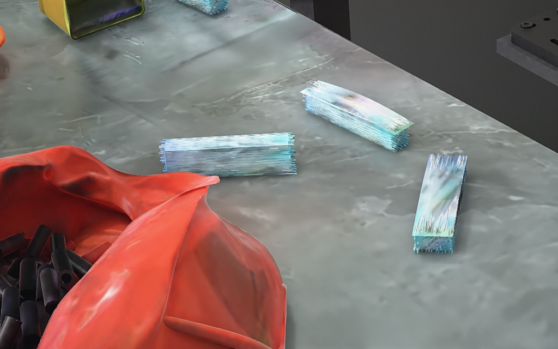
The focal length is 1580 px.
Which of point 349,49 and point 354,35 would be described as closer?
point 349,49

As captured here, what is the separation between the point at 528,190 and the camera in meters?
1.109

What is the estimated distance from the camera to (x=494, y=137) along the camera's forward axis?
1.170m

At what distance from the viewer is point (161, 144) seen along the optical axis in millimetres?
1200

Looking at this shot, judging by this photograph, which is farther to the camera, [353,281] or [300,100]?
[300,100]

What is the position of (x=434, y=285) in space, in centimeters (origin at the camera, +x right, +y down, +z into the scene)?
(10.1, 7.2, 102.4)

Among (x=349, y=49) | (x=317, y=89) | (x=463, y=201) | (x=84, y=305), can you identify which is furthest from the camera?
(x=349, y=49)

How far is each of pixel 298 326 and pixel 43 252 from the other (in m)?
0.179

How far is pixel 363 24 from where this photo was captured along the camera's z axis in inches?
117.11

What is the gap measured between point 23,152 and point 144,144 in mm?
94

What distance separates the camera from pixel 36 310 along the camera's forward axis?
905 mm

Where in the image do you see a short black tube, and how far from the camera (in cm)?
(28,322), 89.2 cm

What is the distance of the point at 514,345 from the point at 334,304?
0.398 ft

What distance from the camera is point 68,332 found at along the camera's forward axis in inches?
33.89

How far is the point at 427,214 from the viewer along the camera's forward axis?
106.1 cm

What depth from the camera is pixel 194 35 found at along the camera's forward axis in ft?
4.413

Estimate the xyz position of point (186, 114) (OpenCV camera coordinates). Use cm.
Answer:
(-7.2, -4.7, 123.5)

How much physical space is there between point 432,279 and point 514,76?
1.783m
